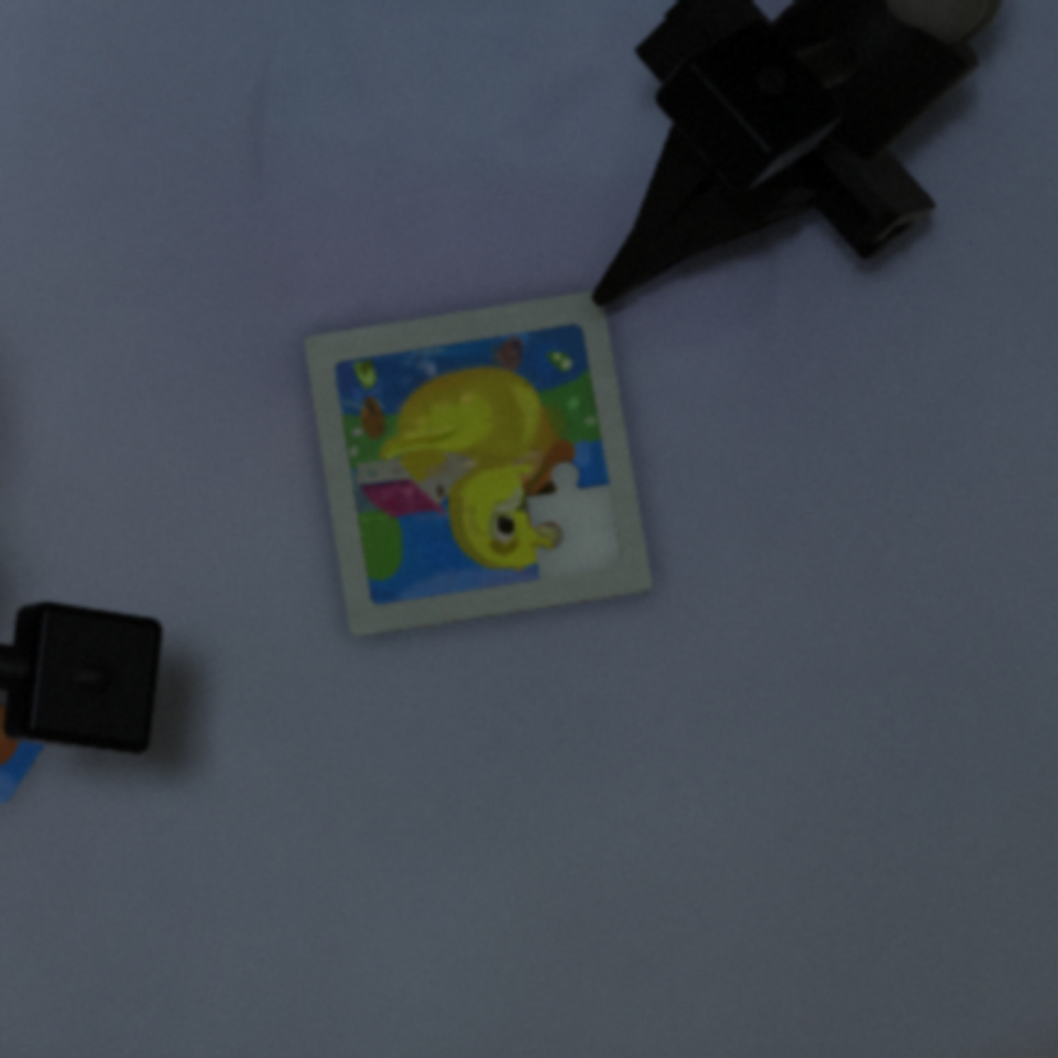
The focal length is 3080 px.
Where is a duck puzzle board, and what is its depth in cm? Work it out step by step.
Pixel: (601, 559)
Opposite edges: (454, 313), (502, 614)
Apparent span = sqrt((502 - 454)^2 + (614 - 313)^2) = 305 px
Real span ≈ 10.9 cm
Depth = focal length * real span / apparent span = 3080 * 10.9 / 305 = 110.1 cm
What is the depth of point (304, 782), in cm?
108.2
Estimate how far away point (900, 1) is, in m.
0.980
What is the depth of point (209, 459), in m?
1.101
